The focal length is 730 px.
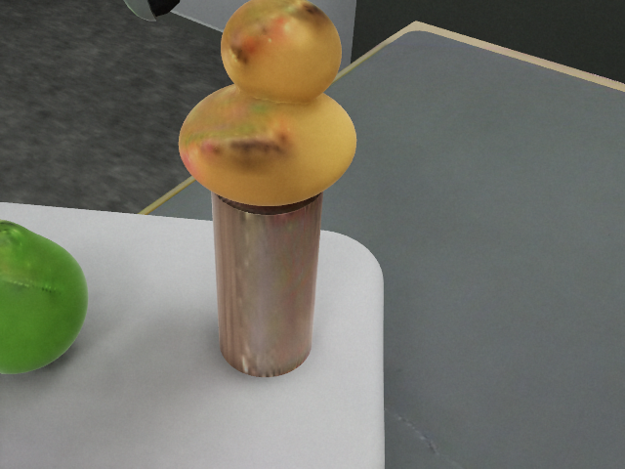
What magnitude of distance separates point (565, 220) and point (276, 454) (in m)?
0.371

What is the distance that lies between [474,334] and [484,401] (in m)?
0.054

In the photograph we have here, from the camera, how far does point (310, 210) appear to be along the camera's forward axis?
0.282m

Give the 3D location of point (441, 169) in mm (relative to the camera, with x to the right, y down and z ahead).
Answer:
(112, -56, 632)

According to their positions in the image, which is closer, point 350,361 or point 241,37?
point 241,37

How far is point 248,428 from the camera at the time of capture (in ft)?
1.037

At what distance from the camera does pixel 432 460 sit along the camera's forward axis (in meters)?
0.414

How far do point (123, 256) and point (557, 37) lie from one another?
58.52 inches

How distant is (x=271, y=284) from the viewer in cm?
29.8

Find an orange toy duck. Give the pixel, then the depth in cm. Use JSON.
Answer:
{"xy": [266, 120], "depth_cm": 25.4}

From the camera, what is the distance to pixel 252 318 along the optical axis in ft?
1.022

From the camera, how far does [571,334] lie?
0.493 meters

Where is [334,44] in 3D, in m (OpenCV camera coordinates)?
(0.008, -0.067, 0.257)

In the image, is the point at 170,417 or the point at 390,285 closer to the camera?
the point at 170,417

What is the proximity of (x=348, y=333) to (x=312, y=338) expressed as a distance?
1.8 centimetres

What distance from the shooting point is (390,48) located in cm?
80.3

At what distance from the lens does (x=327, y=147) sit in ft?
0.854

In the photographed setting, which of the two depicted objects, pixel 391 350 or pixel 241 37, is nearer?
pixel 241 37
